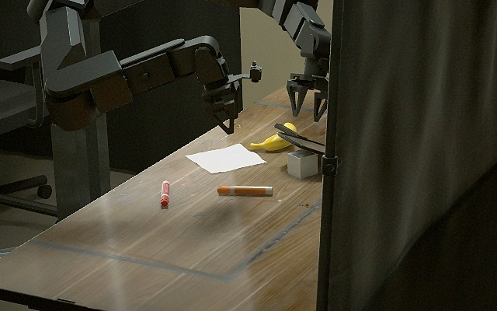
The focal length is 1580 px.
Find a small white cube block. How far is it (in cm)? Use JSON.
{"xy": [305, 165], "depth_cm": 366.7}
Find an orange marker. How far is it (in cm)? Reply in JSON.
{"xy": [254, 190], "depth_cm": 357.4}
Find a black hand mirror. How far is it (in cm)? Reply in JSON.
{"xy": [289, 133], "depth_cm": 382.9}
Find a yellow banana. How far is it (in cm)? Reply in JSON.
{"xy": [271, 145], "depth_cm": 384.2}
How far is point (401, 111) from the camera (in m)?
3.078
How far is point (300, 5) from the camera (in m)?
3.940
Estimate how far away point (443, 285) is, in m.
3.557
